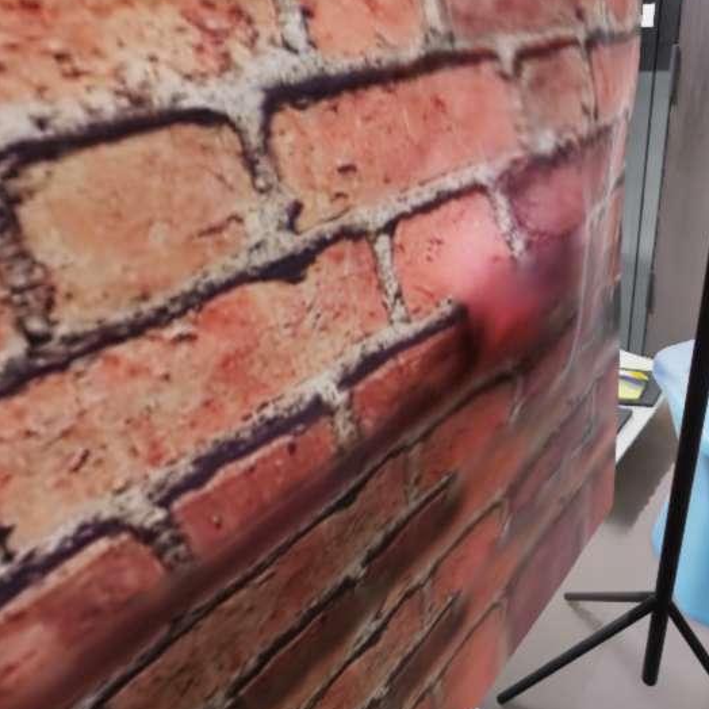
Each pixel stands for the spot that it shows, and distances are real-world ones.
**Straight-line distance, point [636, 494] to point [391, 448]?**
46.9 inches.

**Could you work out the distance between point [371, 96] and point [372, 436]?**
7.1 inches.

**the depth at point [209, 643]?**
11.7 inches.

**Give the 3D distance separating point [209, 643] and point [705, 134].**
61.4 inches.

